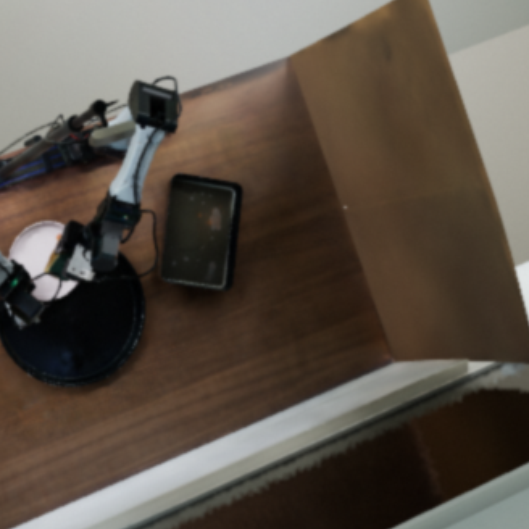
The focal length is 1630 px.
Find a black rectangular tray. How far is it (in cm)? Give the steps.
Position in the image: (195, 233)
Edges: (194, 286), (206, 177)
Size in pixels = √((206 − 194)² + (286 − 177)²) = 110 px
Real size ≈ 26.6 cm
Depth = focal length × real size ÷ size in pixels = 1630 × 26.6 ÷ 110 = 394.2 cm
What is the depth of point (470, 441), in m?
3.13
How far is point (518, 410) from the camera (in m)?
3.25
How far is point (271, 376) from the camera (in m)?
3.99
